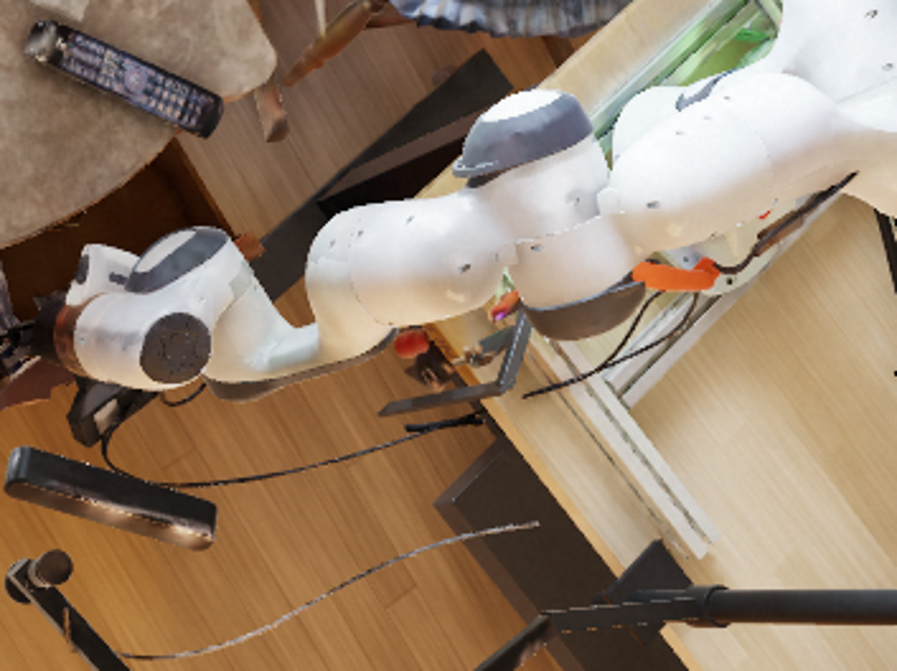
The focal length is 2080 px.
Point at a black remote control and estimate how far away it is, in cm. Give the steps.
Pixel: (199, 113)
Edge pixels: (30, 35), (220, 120)
Size in the image = sqrt((220 - 30)^2 + (120 - 35)^2) = 208 px
True size ≈ 21.8 cm
Depth = focal length * true size / size in the image = 2080 * 21.8 / 208 = 218.0 cm
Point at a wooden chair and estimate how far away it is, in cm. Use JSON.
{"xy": [341, 29], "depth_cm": 261.8}
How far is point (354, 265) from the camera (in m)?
1.792
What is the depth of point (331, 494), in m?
2.817
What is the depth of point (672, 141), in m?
1.712
